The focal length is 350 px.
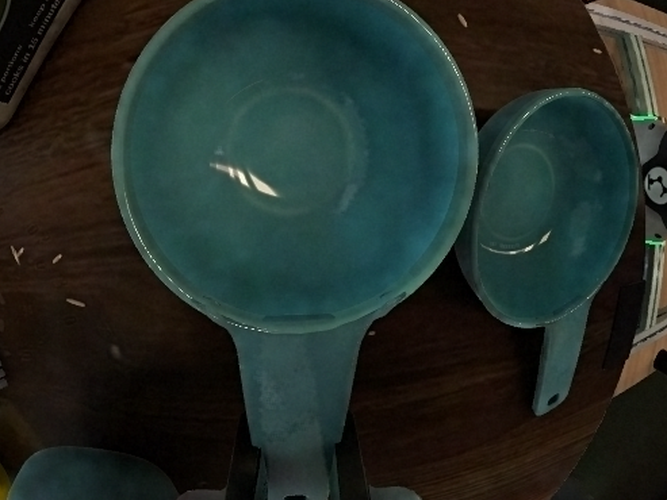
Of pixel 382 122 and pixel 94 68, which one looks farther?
pixel 94 68

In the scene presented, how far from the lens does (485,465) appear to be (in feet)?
0.522

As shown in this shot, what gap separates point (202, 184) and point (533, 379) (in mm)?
172

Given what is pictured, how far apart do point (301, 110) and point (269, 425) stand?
0.239 ft

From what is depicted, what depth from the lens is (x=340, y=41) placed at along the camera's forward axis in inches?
2.45

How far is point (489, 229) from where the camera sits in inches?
4.96

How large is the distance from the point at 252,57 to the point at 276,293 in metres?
0.050

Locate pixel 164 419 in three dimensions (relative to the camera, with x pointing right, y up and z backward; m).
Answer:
(-0.074, -0.078, -0.132)

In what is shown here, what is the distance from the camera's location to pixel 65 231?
0.367ft

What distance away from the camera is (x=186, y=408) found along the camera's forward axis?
13.2 cm

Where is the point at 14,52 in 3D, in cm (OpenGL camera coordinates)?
(-11.5, 7.3, -7.4)

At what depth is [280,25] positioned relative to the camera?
58mm

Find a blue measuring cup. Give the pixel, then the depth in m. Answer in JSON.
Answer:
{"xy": [301, 176], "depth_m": 0.081}

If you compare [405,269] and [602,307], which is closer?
[405,269]

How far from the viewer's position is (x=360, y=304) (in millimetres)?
64

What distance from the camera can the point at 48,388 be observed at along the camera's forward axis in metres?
0.124

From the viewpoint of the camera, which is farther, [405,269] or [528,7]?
[528,7]

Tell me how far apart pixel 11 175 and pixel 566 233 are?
0.242m
